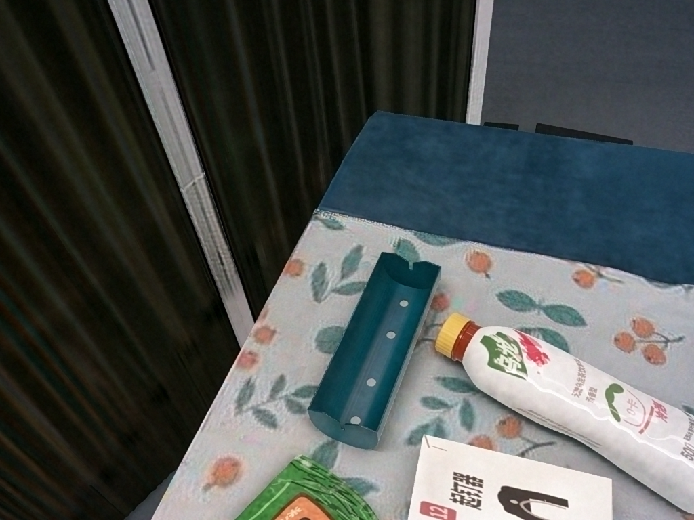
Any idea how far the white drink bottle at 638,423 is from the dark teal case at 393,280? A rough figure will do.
10 in.
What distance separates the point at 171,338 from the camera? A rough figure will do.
40 in.
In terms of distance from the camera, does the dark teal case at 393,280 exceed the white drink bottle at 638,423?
Yes.
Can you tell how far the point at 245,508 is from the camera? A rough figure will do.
17 in.
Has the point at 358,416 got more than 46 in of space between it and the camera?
No.
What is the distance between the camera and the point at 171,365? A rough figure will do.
42 in.
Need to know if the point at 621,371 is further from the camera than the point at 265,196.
No.
